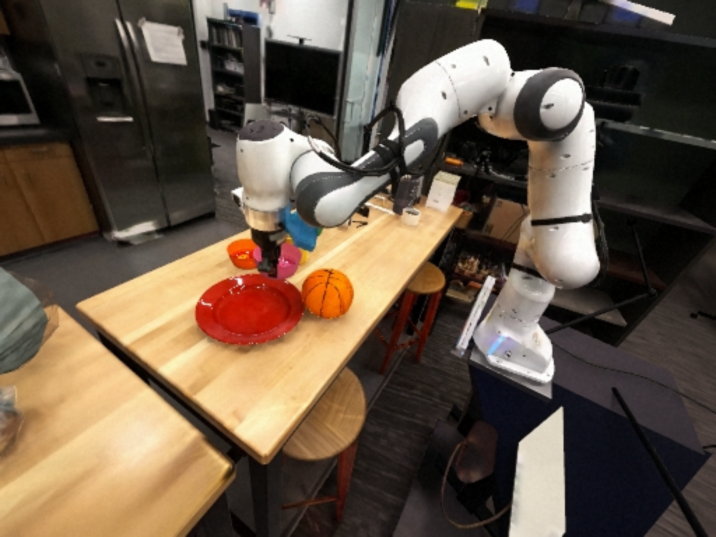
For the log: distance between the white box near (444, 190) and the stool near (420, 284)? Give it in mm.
approximately 485mm
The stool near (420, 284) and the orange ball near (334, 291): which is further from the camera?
the stool
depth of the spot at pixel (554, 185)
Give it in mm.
approximately 583mm
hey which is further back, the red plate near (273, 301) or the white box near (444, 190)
the white box
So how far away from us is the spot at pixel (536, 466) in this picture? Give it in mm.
approximately 591mm
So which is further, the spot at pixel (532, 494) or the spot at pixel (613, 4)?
the spot at pixel (613, 4)
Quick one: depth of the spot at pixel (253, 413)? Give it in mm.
approximately 565mm
